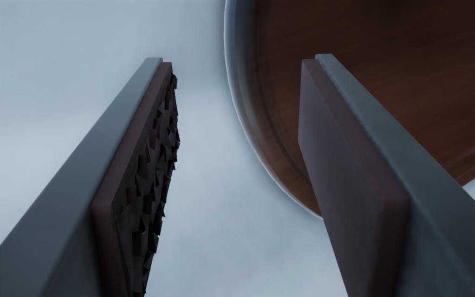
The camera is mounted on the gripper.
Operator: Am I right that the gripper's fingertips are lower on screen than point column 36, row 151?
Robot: no
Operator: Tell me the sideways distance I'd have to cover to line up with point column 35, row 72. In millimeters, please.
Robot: 60 millimeters to the left
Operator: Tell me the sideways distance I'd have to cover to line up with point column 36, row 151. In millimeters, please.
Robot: 62 millimeters to the left
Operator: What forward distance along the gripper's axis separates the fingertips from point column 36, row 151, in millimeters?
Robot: approximately 33 millimeters
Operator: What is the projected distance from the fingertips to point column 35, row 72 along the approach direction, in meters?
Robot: approximately 0.039 meters
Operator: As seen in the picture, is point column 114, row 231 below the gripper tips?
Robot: yes
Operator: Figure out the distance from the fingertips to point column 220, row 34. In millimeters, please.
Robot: approximately 62 millimeters
